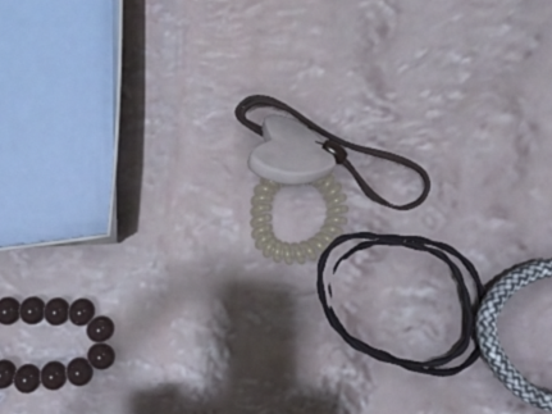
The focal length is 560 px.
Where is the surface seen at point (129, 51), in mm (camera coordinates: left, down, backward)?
(62, -64, -228)

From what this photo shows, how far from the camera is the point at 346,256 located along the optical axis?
219 mm

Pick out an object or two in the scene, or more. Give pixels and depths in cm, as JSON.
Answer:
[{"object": "white heart-shaped charm", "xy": [274, 157], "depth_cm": 20.5}, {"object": "black hair tie", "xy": [418, 244], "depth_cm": 22.2}]

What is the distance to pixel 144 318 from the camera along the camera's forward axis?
207 millimetres

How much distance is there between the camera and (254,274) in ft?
0.705

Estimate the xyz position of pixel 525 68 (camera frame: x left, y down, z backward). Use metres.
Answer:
(-0.100, -0.057, -0.246)

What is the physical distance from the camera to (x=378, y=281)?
220mm

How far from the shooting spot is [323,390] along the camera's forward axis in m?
0.209

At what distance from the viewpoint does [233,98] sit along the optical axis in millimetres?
227

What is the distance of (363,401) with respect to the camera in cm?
21.0

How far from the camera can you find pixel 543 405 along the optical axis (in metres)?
0.212
